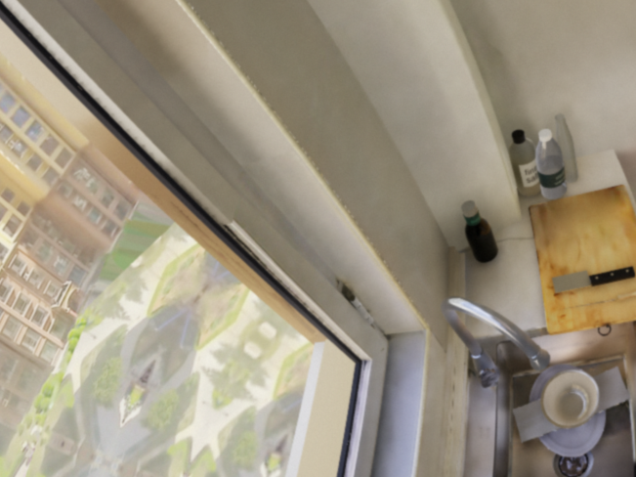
**If you measured from the camera, how much farther would the wooden cutting board @ (603, 244) be than the point at (92, 50)?
a) 11.0 inches b) 42.2 inches c) 5.6 inches d) 21.5 inches**
d

**If you measured from the camera, how much farther would the point at (486, 234) be than the point at (166, 136)?
a) 22.9 inches b) 11.2 inches**
a

**If you measured from the camera, how much farther would the point at (530, 379) be than the point at (337, 325)?
a) 24.5 inches b) 12.9 inches**
b

**Distance from the cream bowl @ (563, 409) to the point at (166, 136)?
a) 61.1 inches b) 29.8 inches c) 42.7 inches d) 87.4 inches**
c

